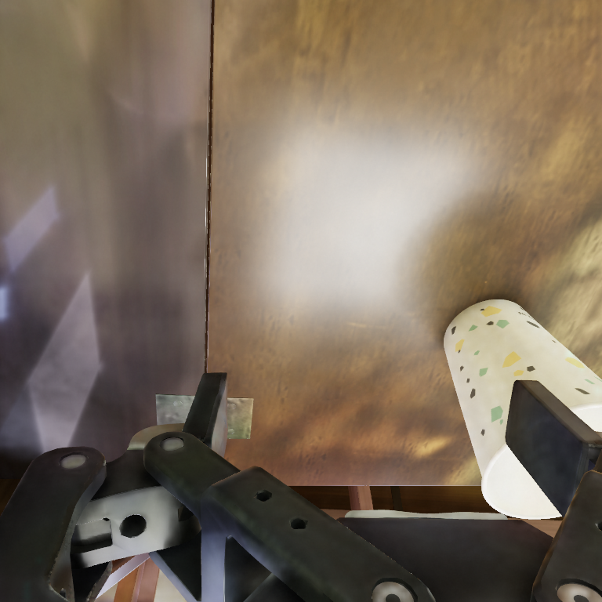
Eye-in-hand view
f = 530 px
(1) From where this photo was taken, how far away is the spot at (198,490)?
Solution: Approximately 9.5 cm.
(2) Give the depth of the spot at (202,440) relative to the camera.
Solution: 11.9 cm or so.
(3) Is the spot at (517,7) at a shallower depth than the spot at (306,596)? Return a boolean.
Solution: False
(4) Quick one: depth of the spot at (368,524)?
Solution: Around 9.3 cm.
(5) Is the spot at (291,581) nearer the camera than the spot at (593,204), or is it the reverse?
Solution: The spot at (291,581), I think.
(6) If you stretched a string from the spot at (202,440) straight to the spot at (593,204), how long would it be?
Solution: They're about 29.1 cm apart.
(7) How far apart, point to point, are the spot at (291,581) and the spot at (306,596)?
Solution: Best guess: 0.3 cm.
